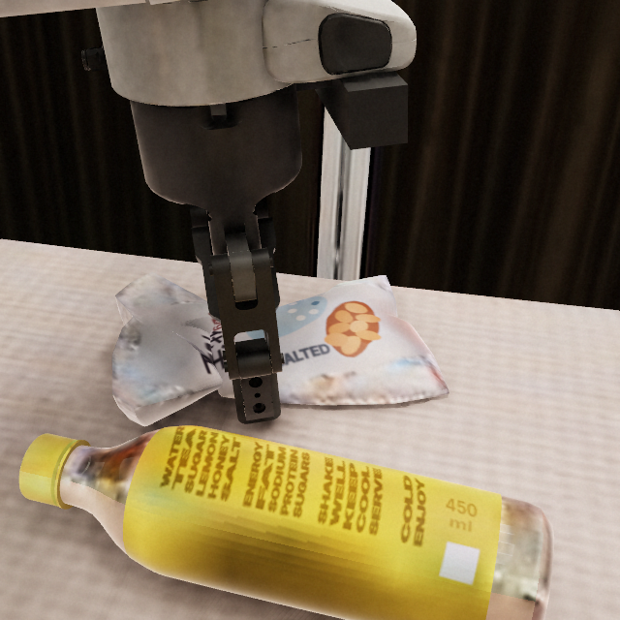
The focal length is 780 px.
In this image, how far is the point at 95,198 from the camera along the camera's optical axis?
1007 mm

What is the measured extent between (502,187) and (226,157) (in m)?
0.709

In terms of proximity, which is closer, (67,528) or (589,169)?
(67,528)

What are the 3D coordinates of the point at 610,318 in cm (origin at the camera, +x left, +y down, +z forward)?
(-18.7, 0.5, 48.8)

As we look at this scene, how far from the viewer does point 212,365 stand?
413 mm

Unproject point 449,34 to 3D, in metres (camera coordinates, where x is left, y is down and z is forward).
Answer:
(-0.154, -0.303, 0.862)

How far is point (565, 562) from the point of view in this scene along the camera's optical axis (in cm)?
33.0

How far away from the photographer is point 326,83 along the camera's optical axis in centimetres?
35.1

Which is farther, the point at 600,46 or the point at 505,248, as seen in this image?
the point at 505,248

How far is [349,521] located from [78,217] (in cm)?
83.9

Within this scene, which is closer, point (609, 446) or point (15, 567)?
point (15, 567)

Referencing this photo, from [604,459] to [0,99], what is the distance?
843 mm

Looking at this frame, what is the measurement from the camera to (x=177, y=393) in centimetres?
38.5

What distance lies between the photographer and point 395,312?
479 millimetres

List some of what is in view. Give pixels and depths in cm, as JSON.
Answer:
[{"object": "white snack bag", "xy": [333, 325], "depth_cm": 42.9}, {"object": "bottle", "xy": [330, 562], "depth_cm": 27.3}]

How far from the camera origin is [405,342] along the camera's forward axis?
17.17 inches

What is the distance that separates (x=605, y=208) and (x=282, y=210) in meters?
0.418

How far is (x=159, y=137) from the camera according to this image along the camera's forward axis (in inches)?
13.13
